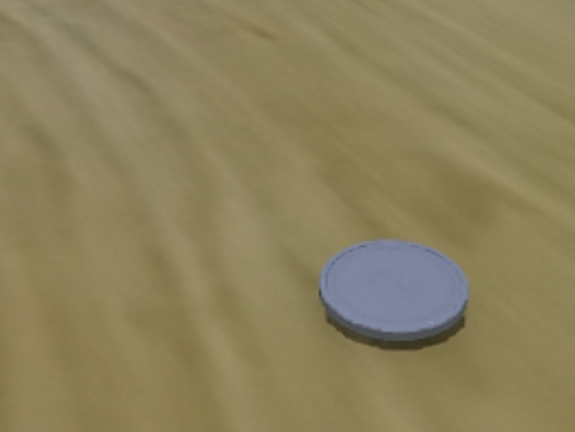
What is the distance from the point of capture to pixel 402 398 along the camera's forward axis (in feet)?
0.306

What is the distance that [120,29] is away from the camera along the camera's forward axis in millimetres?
187

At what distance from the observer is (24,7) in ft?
0.646

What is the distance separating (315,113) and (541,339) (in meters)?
0.068

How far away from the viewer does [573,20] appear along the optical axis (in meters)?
0.194

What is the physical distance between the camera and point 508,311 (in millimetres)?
106

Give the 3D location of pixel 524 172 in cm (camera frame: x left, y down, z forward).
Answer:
(-3.9, -0.7, 13.6)

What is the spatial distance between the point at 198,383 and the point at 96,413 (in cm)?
1.2

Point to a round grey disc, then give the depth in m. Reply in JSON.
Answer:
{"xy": [419, 296], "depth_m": 0.105}

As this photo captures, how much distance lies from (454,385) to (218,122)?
73 mm

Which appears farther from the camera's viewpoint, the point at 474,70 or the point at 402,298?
the point at 474,70

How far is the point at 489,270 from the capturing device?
0.113 m

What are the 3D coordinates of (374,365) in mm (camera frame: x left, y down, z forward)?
(-10, 18, 98)

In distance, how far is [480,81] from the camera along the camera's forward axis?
16.6cm

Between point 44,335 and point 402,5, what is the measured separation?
13.0cm

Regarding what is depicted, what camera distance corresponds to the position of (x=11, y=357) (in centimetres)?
10.1

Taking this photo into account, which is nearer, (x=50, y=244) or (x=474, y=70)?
(x=50, y=244)
